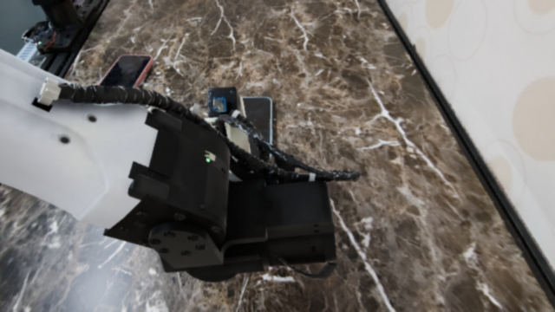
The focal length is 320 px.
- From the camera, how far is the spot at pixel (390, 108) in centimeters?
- 56.2 cm
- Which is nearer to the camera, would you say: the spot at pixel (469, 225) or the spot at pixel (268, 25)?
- The spot at pixel (469, 225)
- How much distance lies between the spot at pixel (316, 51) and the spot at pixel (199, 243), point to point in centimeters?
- 57.4 cm
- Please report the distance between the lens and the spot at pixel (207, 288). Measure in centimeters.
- 37.5 cm
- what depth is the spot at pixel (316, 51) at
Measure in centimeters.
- 68.2 cm
